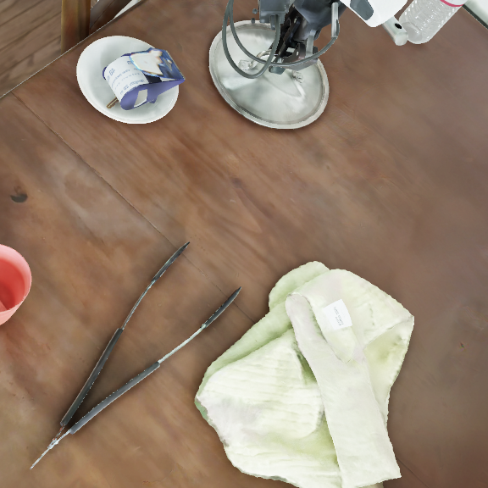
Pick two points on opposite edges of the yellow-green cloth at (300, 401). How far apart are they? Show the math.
Actual size ~ 28.1 cm
Opposite edges: (293, 485), (312, 262)
Size in pixels = sqrt((312 - 293)**2 + (485 - 262)**2) = 224 px
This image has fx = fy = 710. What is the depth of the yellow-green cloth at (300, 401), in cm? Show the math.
Distance = focal length * actual size / size in pixels = 710 * 28.1 / 224 = 89.1 cm
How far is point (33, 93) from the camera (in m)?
0.915
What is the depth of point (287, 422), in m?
0.799
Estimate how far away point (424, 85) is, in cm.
114.7
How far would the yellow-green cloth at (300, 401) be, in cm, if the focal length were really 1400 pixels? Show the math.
Distance = focal length * actual size / size in pixels = 1400 * 28.1 / 224 = 175.6 cm
